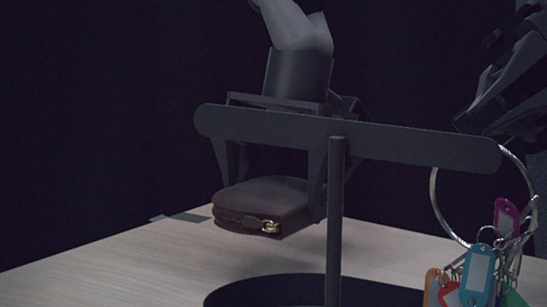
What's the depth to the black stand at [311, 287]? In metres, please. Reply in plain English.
1.38 m from the camera.
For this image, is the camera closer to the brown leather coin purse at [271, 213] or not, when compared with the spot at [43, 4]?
yes
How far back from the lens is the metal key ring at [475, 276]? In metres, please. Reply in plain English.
Looks like 1.17 m.
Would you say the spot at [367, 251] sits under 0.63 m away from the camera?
no
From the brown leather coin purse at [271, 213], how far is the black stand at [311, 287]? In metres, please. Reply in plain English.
Looks like 0.07 m.
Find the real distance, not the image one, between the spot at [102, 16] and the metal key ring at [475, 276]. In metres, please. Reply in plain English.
Close to 1.72 m.
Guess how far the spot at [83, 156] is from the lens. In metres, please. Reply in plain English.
It's 2.85 m away.
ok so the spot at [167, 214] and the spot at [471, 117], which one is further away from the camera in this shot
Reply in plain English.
The spot at [167, 214] is the farther one.
